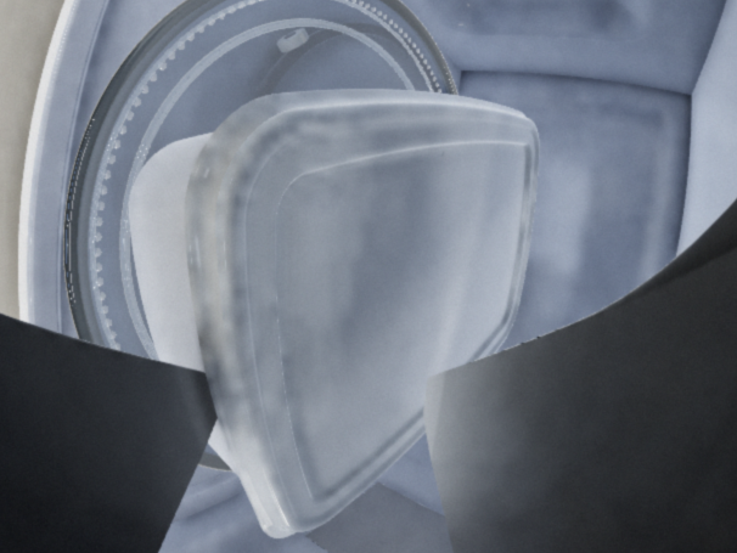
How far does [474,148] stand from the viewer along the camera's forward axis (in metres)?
0.133

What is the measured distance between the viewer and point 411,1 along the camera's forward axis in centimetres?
18.2

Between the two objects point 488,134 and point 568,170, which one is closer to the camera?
point 488,134

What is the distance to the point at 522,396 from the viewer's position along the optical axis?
0.115 feet

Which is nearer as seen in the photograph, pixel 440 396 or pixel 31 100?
pixel 440 396

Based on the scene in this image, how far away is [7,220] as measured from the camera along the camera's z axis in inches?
4.24

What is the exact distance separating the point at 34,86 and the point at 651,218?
0.332 m

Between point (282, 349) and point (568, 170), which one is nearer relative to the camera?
point (282, 349)

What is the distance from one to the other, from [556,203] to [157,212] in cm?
24.1

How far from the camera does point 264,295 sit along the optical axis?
2.90 inches

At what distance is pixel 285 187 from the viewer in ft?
0.233

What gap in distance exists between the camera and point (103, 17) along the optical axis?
0.083 meters

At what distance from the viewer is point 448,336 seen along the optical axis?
15.6 centimetres

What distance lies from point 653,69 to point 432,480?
29.3cm

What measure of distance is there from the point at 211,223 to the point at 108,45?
8.6 cm

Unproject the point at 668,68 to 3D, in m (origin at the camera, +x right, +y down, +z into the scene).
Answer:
(0.178, -0.122, 0.162)

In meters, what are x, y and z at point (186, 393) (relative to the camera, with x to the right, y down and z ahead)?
(-0.035, 0.023, 0.068)
